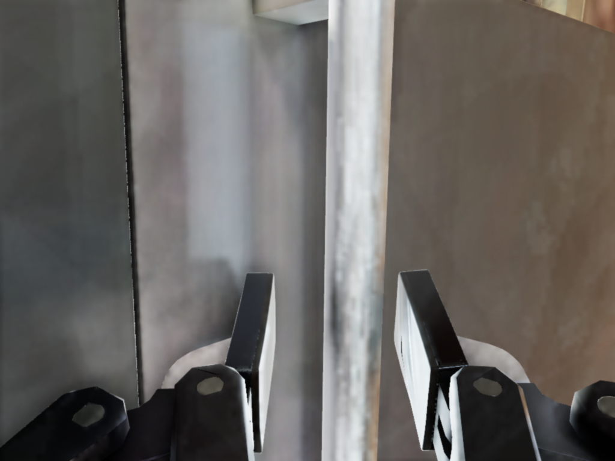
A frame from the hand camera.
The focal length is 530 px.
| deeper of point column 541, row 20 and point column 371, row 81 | point column 541, row 20 |
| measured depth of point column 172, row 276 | 12.2 centimeters |
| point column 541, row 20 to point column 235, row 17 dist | 15.7 centimeters |
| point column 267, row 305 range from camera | 11.5 centimeters |
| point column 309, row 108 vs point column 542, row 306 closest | point column 309, row 108 |
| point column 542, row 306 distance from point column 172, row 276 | 21.4 centimeters |
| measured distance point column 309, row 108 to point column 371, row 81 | 3.7 centimeters |
